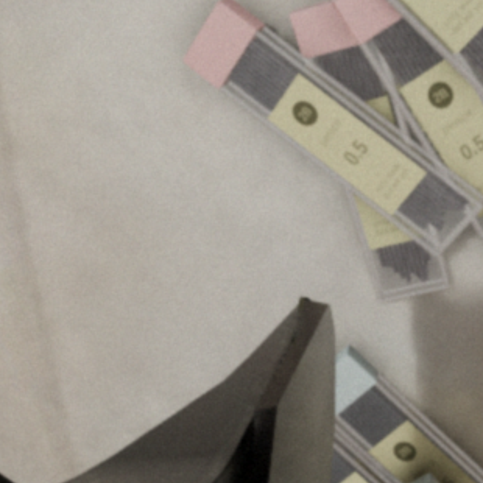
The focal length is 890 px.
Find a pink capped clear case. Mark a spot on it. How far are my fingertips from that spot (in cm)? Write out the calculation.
Where the fingertips would meet: pixel (409, 292), depth ≈ 14.4 cm
Pink capped clear case: pixel (421, 204), depth ≈ 19.7 cm
Forward = object depth − fingertip depth = 19.7 − 14.4 = 5.3 cm
Right of the fingertips ≈ 0.5 cm
Down from the fingertips ≈ -0.9 cm
Total distance = √(forward² + right² + down²) = √(5.3² + 0.5² + (-0.9)²) = 5.4 cm
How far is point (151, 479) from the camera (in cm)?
8.0
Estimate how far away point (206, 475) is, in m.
0.081
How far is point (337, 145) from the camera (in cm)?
19.8
